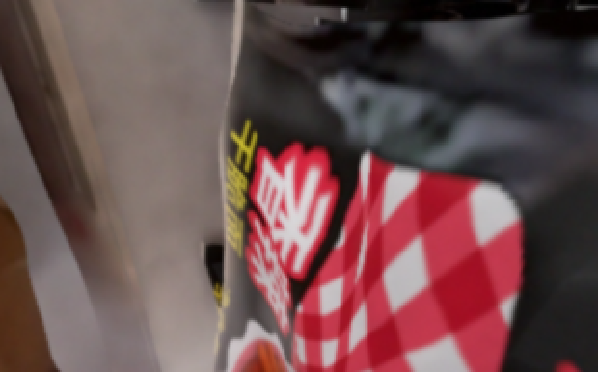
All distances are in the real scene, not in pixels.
Query: Calculate the distance from point [236, 87] to point [392, 124].
Result: 0.067 m
Query: Calculate the distance from point [357, 212] to point [298, 47].
Result: 0.046 m
Query: Calculate the distance from point [560, 303] to point [371, 257].
Result: 0.028 m
Query: What is the distance between the camera and point [357, 212]?
Result: 0.073 m
Query: Check if point [236, 87] is closer to camera than point [384, 124]. Reply YES or NO.
Result: NO
Query: For this image, determine the depth of point [371, 257].
Result: 0.065 m
Query: Give me the depth of point [392, 124].
Result: 0.072 m
